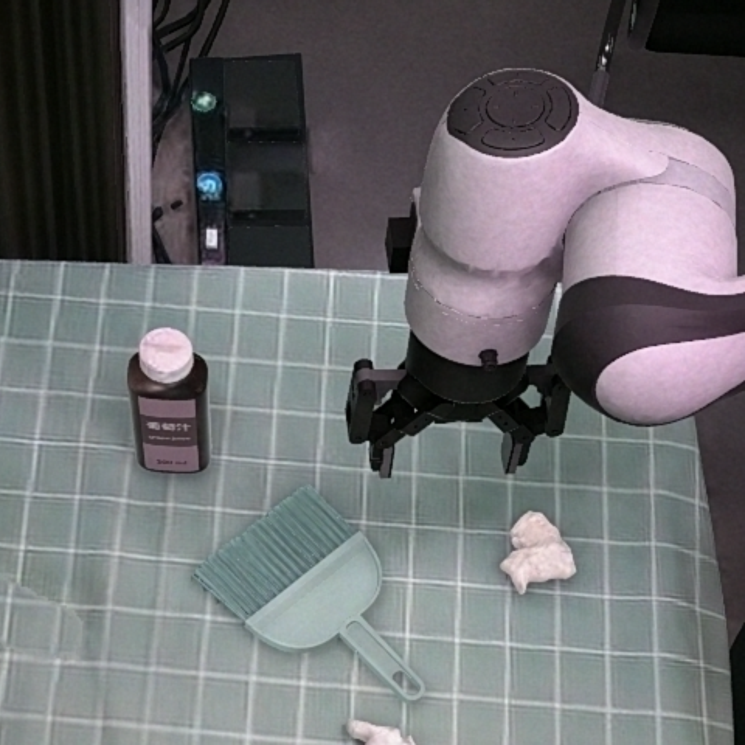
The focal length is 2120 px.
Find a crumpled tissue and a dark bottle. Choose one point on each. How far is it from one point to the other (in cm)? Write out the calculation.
Crumpled tissue: pixel (533, 539), depth ≈ 167.0 cm
Dark bottle: pixel (168, 447), depth ≈ 167.0 cm
Offset in the image plane ≈ 29.6 cm
Depth offset = 167.0 − 167.0 = 0.0 cm
Straight-line distance = √(offset in the image plane² + depth offset²) = √(29.6² + 0.0²) = 29.6 cm
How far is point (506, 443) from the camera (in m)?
1.41
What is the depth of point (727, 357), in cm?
111.8
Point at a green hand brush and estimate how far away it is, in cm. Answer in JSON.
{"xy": [292, 539], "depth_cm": 167.4}
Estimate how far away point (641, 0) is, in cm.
225.4
